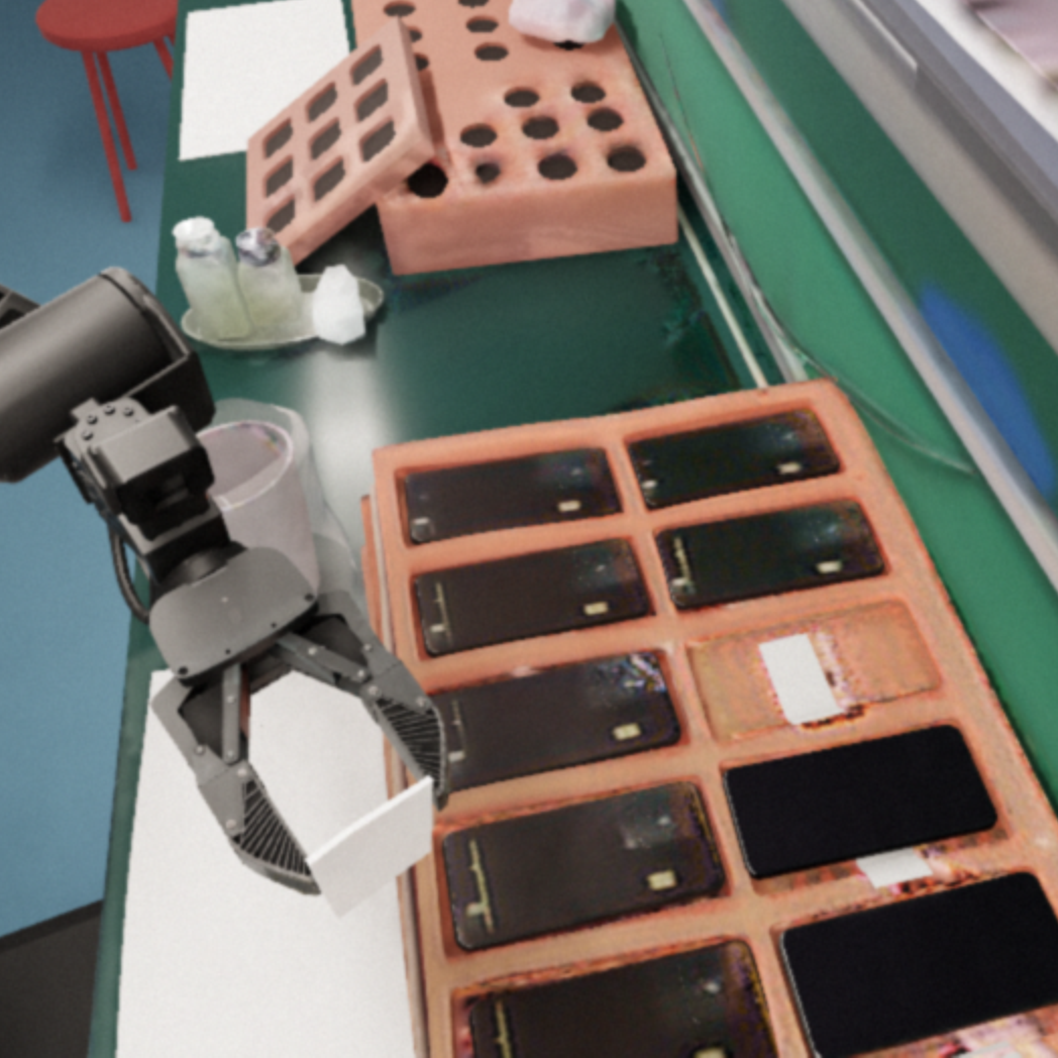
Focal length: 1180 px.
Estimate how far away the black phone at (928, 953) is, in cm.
62.8
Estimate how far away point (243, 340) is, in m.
1.236
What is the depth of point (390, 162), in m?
1.232
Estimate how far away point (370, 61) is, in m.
1.414
